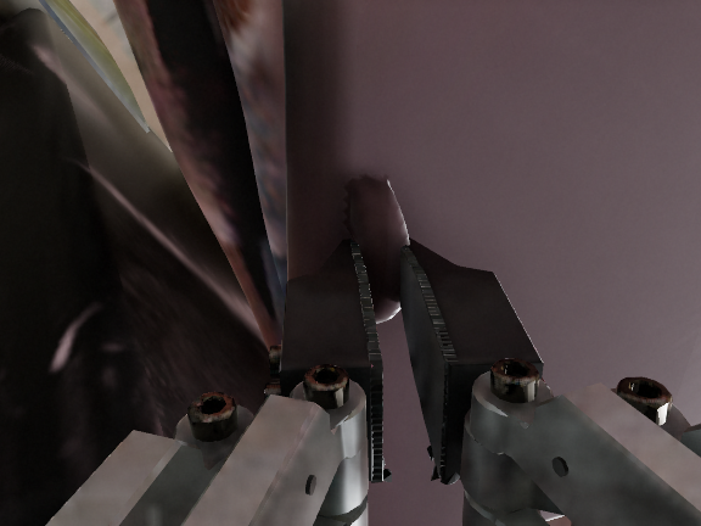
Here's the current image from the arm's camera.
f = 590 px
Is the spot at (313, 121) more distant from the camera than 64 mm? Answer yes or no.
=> yes
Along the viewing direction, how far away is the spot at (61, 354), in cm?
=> 21.5 cm
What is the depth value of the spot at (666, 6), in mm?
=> 128 mm
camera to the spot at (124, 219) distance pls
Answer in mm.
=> 320 mm
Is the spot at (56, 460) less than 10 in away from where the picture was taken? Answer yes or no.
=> yes
